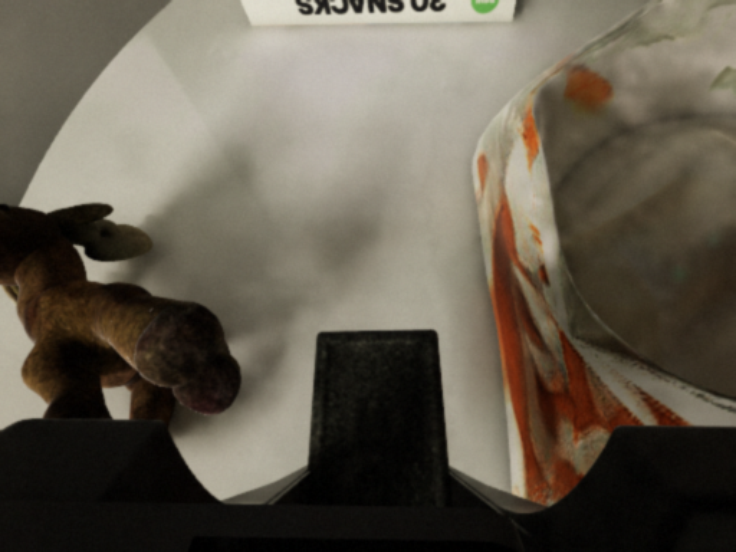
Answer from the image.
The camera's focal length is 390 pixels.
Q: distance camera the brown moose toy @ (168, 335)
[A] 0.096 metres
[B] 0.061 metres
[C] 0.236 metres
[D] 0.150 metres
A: D
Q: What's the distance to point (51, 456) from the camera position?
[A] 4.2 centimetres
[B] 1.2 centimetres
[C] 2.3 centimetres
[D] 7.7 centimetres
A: A
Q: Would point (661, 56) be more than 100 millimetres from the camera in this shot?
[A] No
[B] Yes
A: B
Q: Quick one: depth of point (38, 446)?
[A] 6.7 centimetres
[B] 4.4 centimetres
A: B
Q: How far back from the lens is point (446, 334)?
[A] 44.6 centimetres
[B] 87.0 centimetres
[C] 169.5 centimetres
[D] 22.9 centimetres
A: D
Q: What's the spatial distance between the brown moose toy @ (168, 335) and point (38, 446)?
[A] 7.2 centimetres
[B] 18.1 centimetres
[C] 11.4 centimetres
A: C
